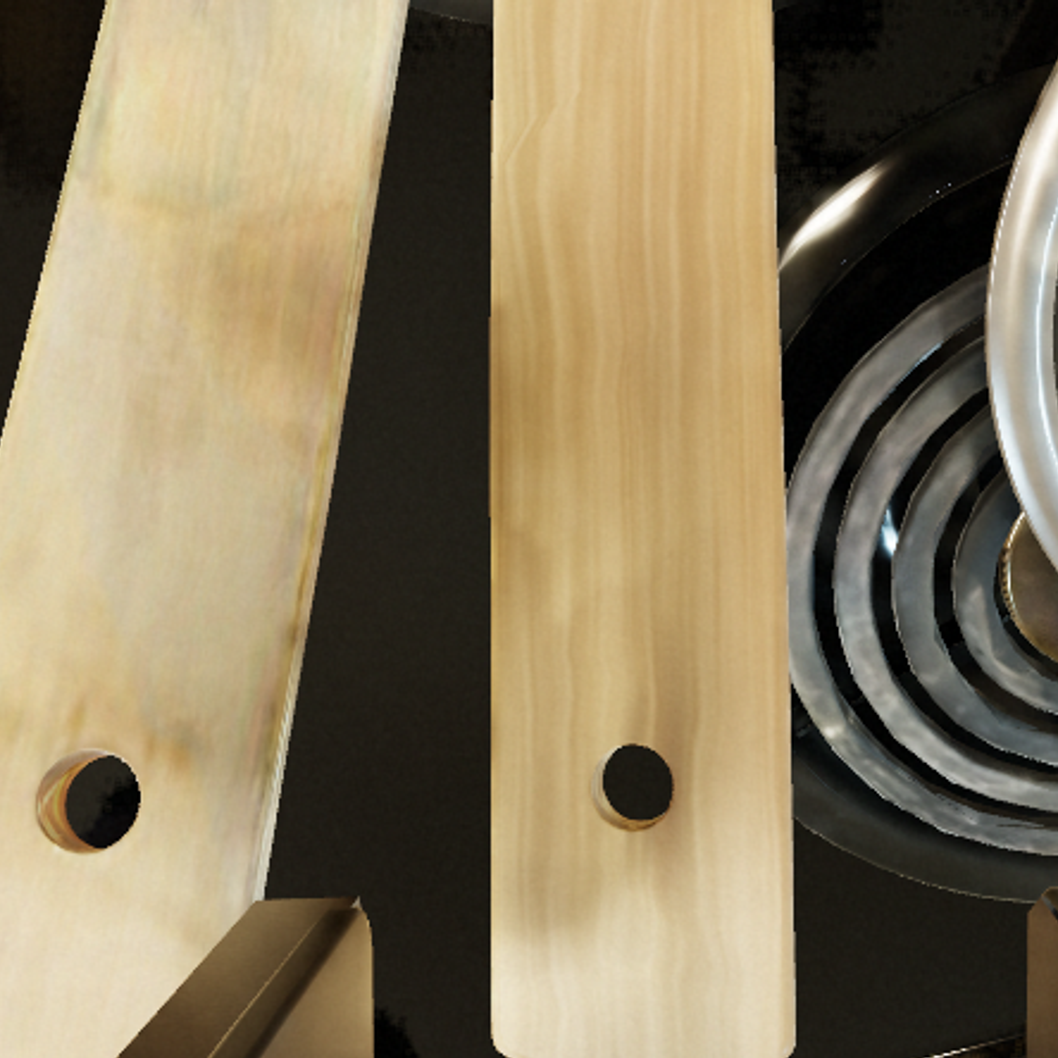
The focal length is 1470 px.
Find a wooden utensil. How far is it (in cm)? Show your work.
Pixel: (618, 430)
Endpoints: (490, 545), (785, 545)
Apparent size = 785 − 490 = 295 px
True size ≈ 2.4 cm
Distance from the camera = focal length × true size / apparent size = 1470 × 2.4 / 295 = 12.0 cm
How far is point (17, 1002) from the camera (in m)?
0.104
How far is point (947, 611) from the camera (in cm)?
34.6
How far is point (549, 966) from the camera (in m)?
0.116
